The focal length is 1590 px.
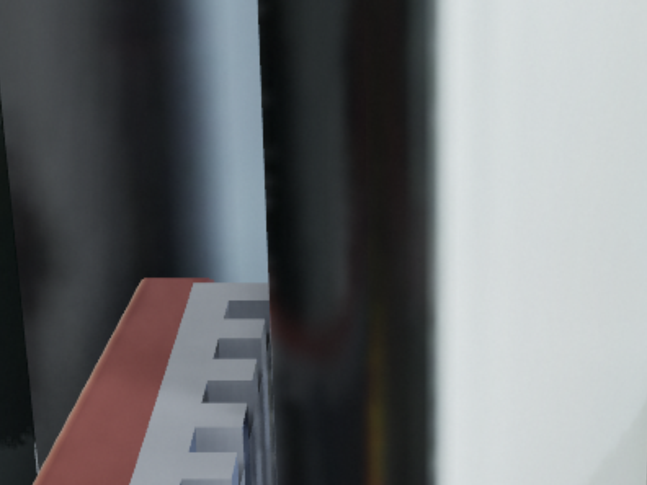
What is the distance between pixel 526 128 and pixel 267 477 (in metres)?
0.025

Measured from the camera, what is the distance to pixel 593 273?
69mm

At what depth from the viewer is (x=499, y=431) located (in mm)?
68

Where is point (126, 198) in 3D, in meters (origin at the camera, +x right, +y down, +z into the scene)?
(-0.011, -0.003, 0.093)

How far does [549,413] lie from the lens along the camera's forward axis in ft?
0.230

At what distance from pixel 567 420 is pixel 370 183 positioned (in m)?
0.017

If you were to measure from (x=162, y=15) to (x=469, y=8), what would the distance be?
34 mm

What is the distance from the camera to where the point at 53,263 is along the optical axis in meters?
0.092

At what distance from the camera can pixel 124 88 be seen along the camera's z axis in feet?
0.297

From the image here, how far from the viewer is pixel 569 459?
2.83 inches

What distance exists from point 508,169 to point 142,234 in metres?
0.036

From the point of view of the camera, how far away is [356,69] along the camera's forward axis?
2.32 inches

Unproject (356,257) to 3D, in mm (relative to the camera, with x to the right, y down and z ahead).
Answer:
(1, 1, 62)

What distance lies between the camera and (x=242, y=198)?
0.098 metres

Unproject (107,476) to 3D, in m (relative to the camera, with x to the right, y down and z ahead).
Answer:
(-0.009, 0.009, 0.066)

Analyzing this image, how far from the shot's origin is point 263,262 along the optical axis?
100 millimetres
